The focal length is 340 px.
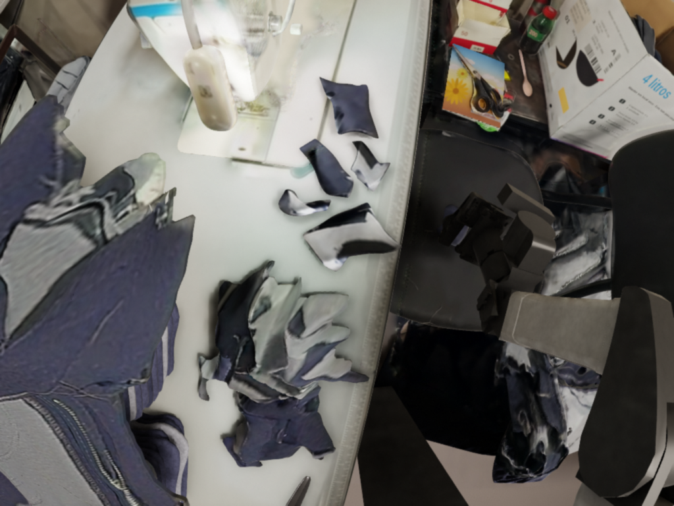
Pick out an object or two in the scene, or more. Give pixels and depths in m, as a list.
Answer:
- small green bottle (528, 42): 0.630 m
- dark blue fabric scrap (299, 427): 0.311 m
- small scrap (286, 205): 0.351 m

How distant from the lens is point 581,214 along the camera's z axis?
0.803 meters

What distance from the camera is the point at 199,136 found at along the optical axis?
376mm

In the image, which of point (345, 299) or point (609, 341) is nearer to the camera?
point (609, 341)

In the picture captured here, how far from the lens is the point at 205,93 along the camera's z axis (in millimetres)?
212

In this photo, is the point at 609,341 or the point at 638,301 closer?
the point at 638,301

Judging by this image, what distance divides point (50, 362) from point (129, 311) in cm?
6.6

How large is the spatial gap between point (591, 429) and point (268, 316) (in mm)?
275

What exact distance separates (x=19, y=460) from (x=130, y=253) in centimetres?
22.5

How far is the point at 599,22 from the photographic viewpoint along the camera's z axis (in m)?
0.400

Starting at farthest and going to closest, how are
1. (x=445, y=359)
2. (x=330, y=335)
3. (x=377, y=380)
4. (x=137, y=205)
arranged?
(x=377, y=380) → (x=445, y=359) → (x=330, y=335) → (x=137, y=205)

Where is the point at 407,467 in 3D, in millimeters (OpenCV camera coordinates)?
(122, 369, 499)

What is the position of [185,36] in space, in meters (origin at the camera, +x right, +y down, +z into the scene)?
(-0.116, -0.165, 0.206)

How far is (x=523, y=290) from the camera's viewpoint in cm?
38.4

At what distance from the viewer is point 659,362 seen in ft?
0.380

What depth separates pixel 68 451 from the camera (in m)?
0.172

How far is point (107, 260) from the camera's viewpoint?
7.64 inches

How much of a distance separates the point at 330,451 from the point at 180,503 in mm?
168
